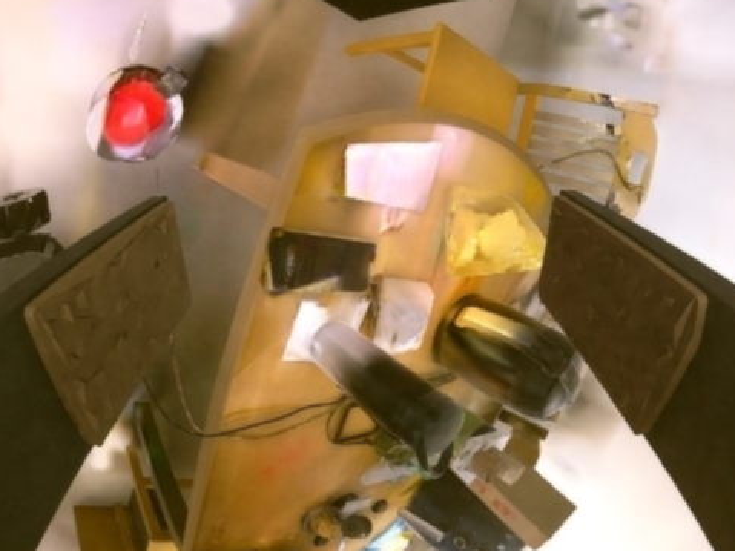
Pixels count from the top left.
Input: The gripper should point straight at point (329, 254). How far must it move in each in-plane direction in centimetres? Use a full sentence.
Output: You point straight at point (329, 254) after moving 3.8 cm left and 16.5 cm down.
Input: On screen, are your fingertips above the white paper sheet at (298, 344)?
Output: Yes.
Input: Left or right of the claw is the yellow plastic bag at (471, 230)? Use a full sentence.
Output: The yellow plastic bag at (471, 230) is positioned to the gripper's right.
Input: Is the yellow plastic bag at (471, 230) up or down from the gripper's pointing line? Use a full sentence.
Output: For pointing at the yellow plastic bag at (471, 230), the required vertical shift in the gripper's frame is down.
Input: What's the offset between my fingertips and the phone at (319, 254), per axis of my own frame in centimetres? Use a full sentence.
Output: Relative to the gripper's fingertips, the phone at (319, 254) is positioned 4.9 cm left, 16.1 cm down and 35.6 cm forward.
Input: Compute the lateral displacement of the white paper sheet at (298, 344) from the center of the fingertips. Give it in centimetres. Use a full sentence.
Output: Relative to the jaws, the side-to-side position of the white paper sheet at (298, 344) is 8.2 cm left.
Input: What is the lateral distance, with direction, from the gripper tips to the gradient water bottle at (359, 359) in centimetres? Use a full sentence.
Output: The left/right gap between the gripper fingers and the gradient water bottle at (359, 359) measures 0.2 cm left.
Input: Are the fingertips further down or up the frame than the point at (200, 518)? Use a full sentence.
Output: In the frame, the fingertips appear further up.
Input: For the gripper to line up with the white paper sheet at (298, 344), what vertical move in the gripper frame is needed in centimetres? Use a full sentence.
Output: In the end effector frame, the vertical misalignment between the approach axis and the white paper sheet at (298, 344) is 28.3 cm down.
